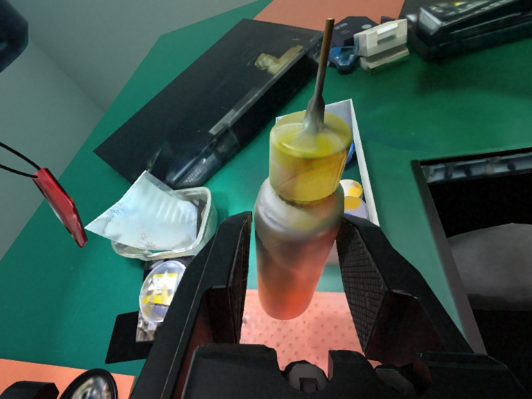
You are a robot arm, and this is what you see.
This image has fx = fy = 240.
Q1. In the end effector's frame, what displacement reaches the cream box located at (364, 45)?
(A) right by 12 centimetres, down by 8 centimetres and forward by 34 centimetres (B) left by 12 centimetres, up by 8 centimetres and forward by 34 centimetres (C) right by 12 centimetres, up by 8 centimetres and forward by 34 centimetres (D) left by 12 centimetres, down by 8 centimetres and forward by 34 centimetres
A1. (C) right by 12 centimetres, up by 8 centimetres and forward by 34 centimetres

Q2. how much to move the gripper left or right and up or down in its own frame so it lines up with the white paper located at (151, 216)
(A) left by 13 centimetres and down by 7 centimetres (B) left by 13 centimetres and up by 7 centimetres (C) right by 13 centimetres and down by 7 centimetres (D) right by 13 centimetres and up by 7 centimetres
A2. (A) left by 13 centimetres and down by 7 centimetres

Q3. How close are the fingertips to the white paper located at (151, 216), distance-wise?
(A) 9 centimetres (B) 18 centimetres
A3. (B) 18 centimetres

